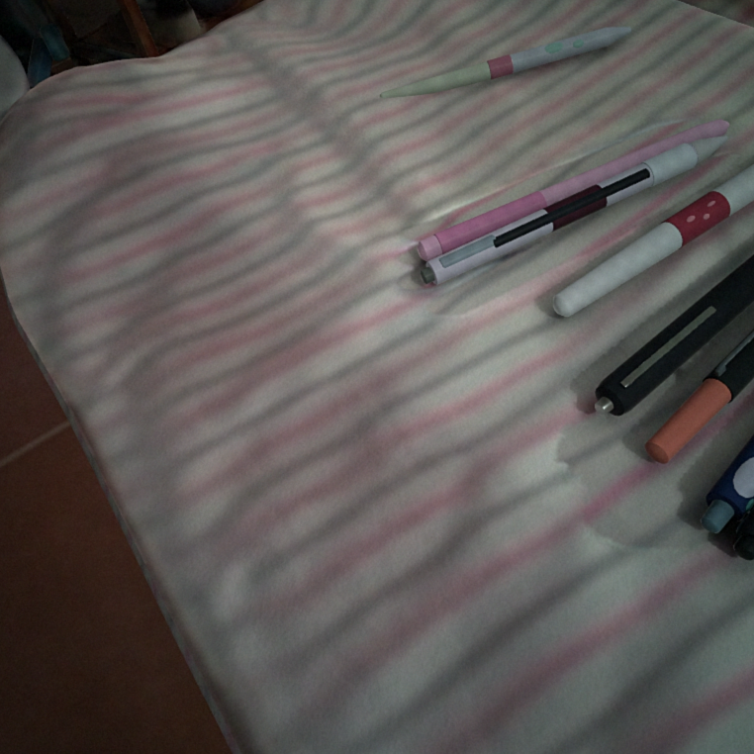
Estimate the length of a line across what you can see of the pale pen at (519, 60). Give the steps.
Physical size ≈ 12.5 cm
Edges: (392, 97), (631, 29)
Apparent size = sqrt((631 - 392)^2 + (97 - 29)^2) = 248 px
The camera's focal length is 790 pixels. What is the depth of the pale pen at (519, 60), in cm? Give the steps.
Distance = focal length * physical size / apparent size = 790 * 12.5 / 248 = 39.8 cm
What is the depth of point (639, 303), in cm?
28.0
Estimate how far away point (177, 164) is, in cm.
39.7
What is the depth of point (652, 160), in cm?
31.7
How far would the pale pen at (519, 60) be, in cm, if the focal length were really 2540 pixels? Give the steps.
Distance = focal length * physical size / apparent size = 2540 * 12.5 / 248 = 128.0 cm
